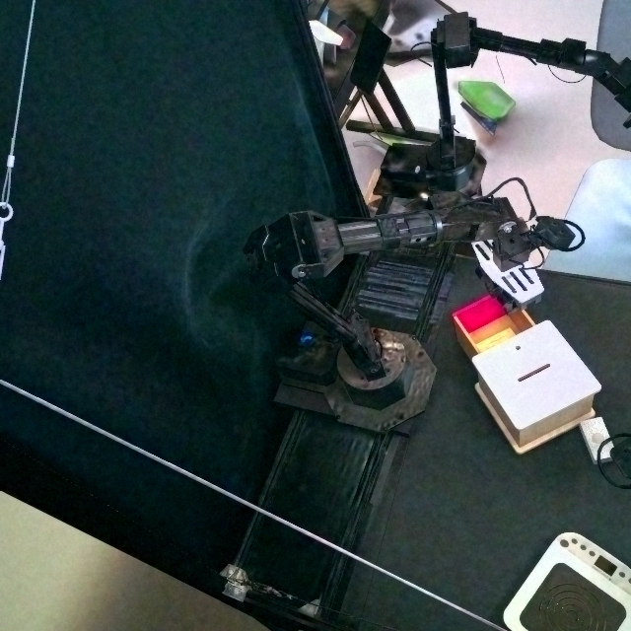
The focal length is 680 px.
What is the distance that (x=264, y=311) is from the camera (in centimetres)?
123.0

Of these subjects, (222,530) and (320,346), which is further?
(320,346)

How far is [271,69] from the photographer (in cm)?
99.3

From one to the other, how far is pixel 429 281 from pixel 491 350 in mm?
282

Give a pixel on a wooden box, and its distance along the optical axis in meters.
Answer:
[547, 371], 1.101 meters

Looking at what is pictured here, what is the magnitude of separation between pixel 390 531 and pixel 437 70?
0.83 meters

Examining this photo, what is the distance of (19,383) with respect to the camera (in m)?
0.67

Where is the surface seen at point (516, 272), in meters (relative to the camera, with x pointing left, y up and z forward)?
(-0.308, 0.066, 1.036)

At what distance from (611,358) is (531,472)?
0.848 feet

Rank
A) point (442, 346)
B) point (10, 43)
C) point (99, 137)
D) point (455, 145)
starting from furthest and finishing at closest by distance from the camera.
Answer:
point (455, 145)
point (442, 346)
point (99, 137)
point (10, 43)

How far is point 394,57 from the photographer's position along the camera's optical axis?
2.83 m

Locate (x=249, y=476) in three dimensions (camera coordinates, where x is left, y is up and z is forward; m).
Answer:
(0.123, -0.301, 1.262)

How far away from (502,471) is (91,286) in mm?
756

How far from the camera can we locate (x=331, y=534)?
1.16 meters

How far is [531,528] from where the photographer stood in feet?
3.56

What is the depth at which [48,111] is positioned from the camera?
663 mm

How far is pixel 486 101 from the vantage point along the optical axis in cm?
264.0

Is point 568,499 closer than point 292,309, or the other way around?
point 568,499
